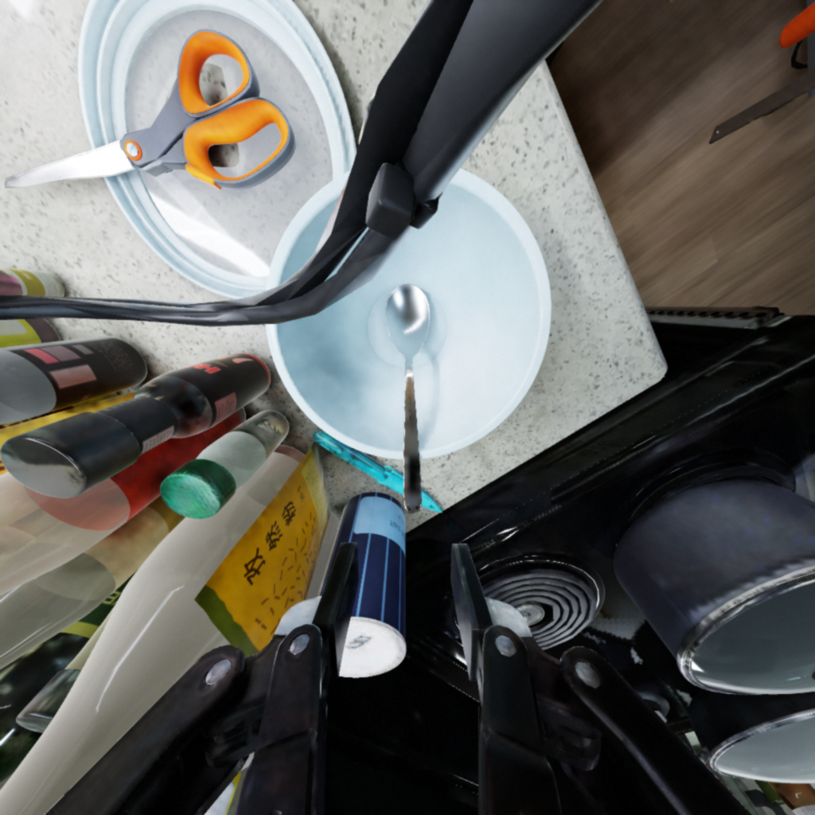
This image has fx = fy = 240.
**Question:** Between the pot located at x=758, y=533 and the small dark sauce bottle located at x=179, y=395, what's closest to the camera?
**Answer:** small dark sauce bottle

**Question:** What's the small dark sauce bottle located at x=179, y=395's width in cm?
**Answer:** 4.6

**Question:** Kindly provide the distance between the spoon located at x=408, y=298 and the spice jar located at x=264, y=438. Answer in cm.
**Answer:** 18.5

